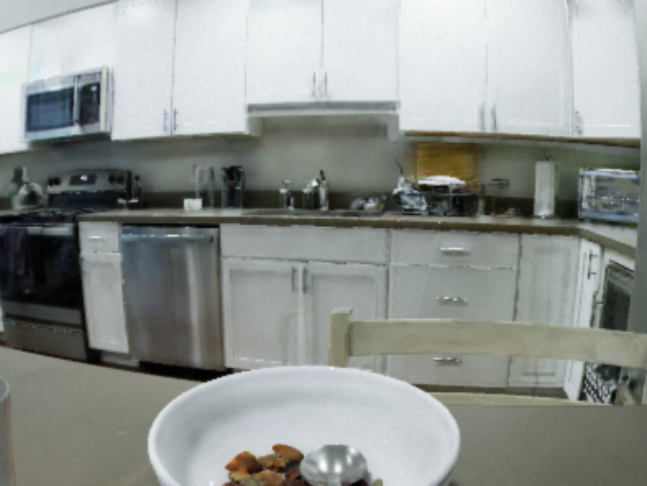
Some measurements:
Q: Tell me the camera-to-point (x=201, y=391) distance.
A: around 28.8 centimeters
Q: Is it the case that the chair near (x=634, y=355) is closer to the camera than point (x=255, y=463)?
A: no
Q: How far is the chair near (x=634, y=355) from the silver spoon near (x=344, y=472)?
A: around 47.0 centimeters
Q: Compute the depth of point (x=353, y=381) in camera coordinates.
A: around 31.7 centimeters
